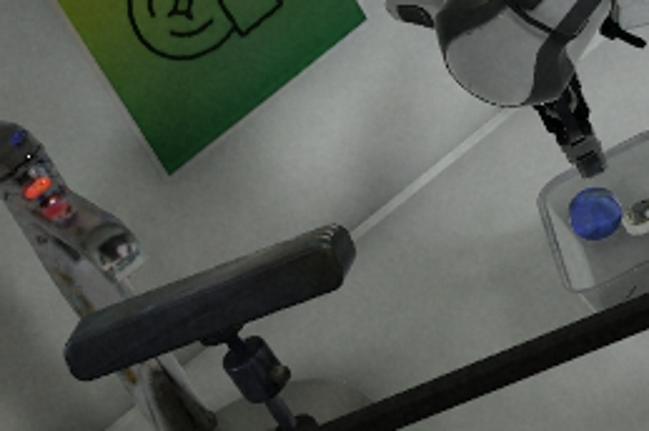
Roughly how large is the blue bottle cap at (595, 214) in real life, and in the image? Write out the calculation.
True size ~ 3.9 cm
Edge pixels: (569, 214), (620, 214)
Size in pixels = 620 - 569 = 51 px
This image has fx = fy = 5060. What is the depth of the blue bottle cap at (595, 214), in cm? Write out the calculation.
Depth = focal length * true size / size in pixels = 5060 * 3.9 / 51 = 386.9 cm
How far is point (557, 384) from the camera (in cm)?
367.6
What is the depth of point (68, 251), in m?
3.702
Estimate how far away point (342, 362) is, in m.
3.833
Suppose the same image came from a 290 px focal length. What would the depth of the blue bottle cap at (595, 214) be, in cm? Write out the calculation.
Depth = focal length * true size / size in pixels = 290 * 3.9 / 51 = 22.2 cm
